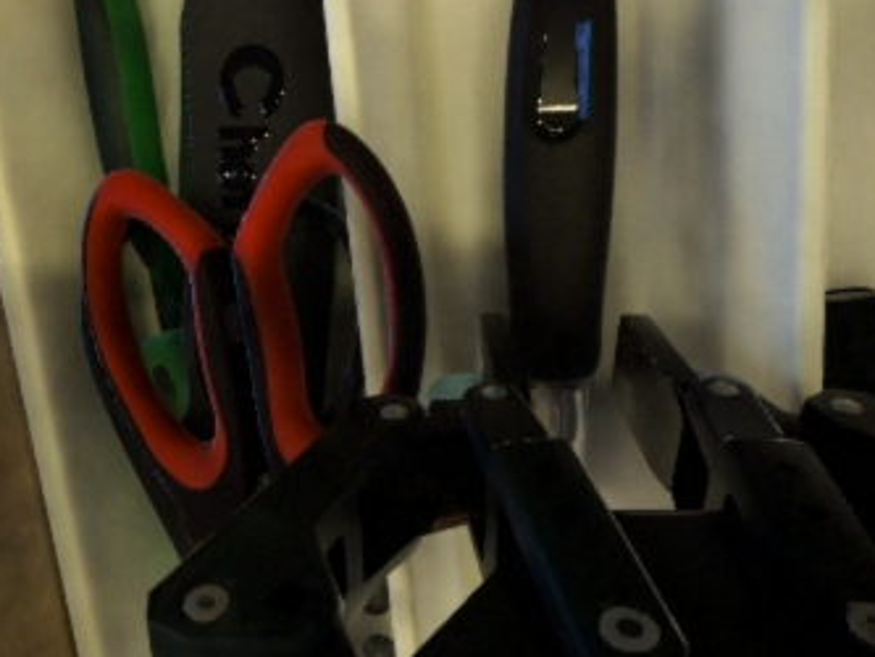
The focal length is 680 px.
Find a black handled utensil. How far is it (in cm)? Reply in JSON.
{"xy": [545, 224], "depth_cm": 16.7}
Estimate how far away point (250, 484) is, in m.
0.166
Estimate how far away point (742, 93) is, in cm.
15.3
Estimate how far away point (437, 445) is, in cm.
11.9
